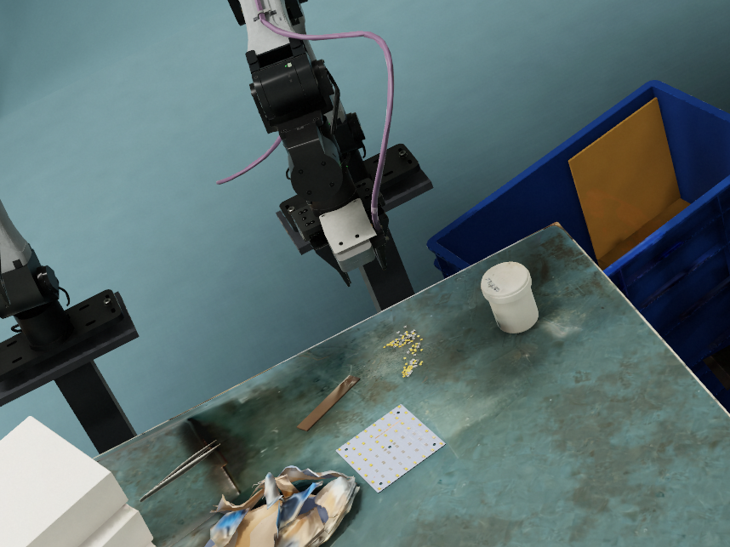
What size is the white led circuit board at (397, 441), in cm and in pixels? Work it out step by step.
Physical size ~ 10.1 cm
Edges: (357, 472), (423, 423)
Size in pixels = sqrt((423 - 357)**2 + (472 - 423)**2) = 82 px
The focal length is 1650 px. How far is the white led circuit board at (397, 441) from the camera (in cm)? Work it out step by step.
Depth = focal length * physical size / size in pixels = 1650 * 10.1 / 82 = 203.2 cm
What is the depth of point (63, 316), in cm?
223.8
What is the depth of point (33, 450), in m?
1.850
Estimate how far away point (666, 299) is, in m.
2.492
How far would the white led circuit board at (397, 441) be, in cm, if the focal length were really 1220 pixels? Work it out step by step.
Depth = focal length * physical size / size in pixels = 1220 * 10.1 / 82 = 150.3 cm
